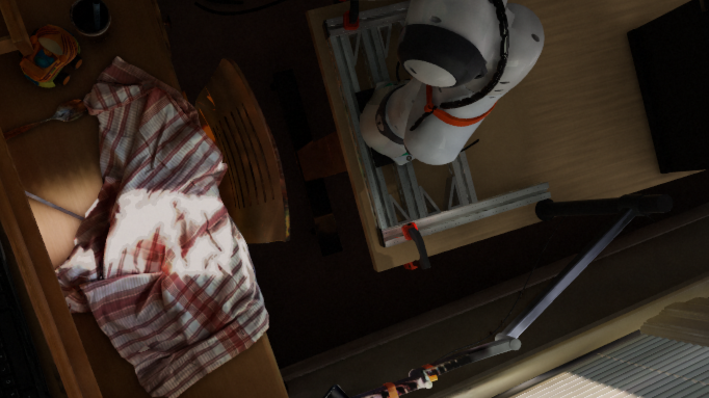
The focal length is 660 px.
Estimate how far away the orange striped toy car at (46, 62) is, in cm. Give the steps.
Actual span: about 12.3 cm
Edges: (33, 82), (68, 31)
Span in pixels = sqrt((68 - 33)^2 + (82 - 31)^2) = 62 px
Depth = focal length * actual span / span in pixels = 660 * 12.3 / 62 = 130.9 cm
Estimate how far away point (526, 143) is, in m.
1.561
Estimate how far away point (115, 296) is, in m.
1.341
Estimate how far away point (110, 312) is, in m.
1.344
